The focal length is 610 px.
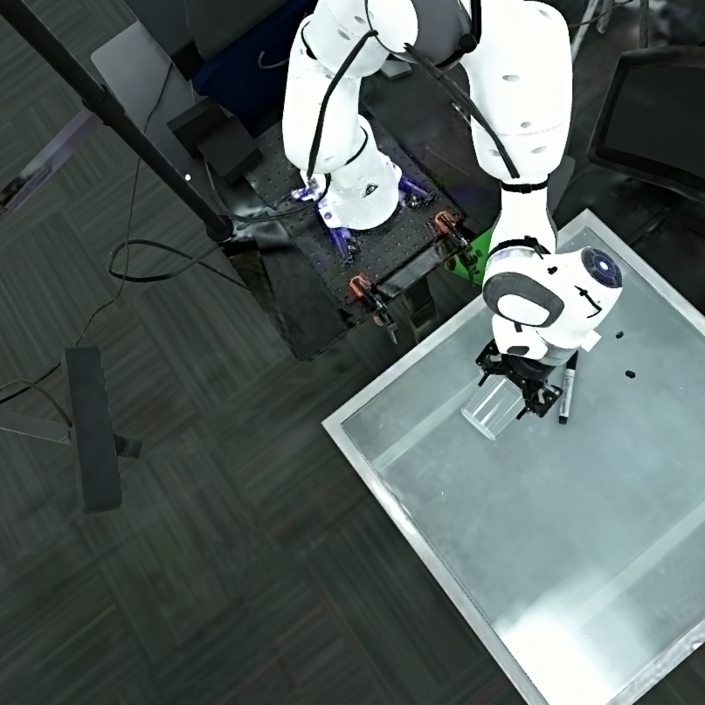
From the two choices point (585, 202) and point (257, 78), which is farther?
point (585, 202)

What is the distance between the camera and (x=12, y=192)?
2.971 ft

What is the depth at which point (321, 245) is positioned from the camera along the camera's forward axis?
126.7cm

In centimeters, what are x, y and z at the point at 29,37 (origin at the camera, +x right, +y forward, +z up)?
(-40.6, 76.6, 39.7)

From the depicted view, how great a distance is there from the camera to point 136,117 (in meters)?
1.462

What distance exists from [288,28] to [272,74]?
10.8cm

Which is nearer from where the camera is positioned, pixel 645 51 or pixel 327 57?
pixel 327 57

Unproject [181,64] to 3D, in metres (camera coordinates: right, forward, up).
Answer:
(-0.396, 1.402, 0.668)

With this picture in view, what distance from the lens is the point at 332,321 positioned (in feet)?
4.040

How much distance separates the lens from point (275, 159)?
4.400 ft

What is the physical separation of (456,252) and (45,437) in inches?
31.80

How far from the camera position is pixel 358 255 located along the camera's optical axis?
4.079 feet

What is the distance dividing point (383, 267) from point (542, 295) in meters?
0.467

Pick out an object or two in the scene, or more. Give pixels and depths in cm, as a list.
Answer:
- small dark box (221, 145): 133.4 cm
- clear cup (492, 421): 103.0 cm

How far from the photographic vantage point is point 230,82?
1.271 metres

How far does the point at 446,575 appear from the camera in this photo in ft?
3.480

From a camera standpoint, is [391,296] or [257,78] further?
[257,78]

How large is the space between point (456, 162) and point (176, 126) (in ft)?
1.966
